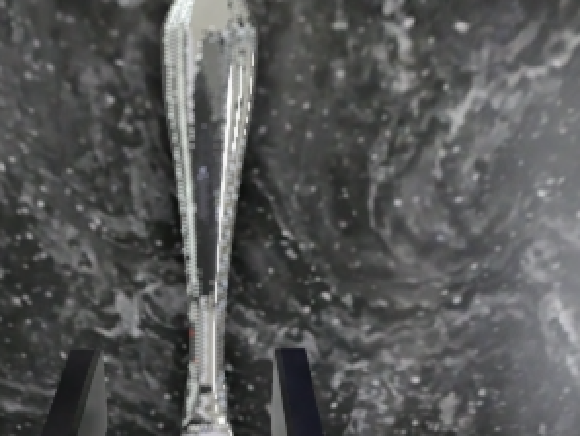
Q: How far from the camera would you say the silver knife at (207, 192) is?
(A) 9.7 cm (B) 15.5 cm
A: B
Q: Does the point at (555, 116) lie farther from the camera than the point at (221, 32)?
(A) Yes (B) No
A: A
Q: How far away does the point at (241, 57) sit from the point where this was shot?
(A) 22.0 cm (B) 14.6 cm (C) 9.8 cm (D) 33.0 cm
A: B
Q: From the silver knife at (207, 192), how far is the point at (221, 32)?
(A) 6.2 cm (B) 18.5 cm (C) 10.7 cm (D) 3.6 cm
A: D
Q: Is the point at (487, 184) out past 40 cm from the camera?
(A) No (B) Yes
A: A
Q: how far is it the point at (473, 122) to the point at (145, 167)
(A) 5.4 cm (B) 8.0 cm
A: B
